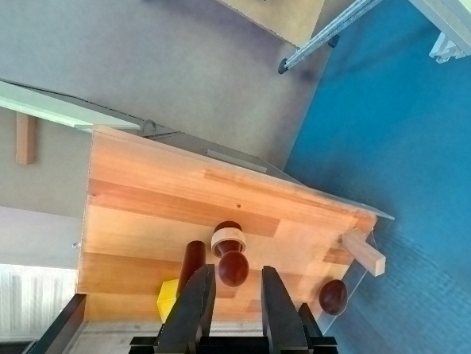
left or right of the gripper, the dark brown egg @ (x=335, y=305)? Tell me briefly.
Easy: right.
left or right of the gripper, the light tan ring @ (x=227, y=234)? Tell me briefly.
Easy: left.
left or right of the gripper, point (x=358, y=188)? Tell me briefly.
Easy: right.
left or right of the gripper, point (x=326, y=218)? Tell me briefly.
Easy: right.
left or right of the gripper, point (x=366, y=159)? Tell me briefly.
Easy: right.
how much further forward from the gripper tips to the light tan ring @ (x=227, y=234)
Tell me briefly.
About 2.6 inches, forward only.
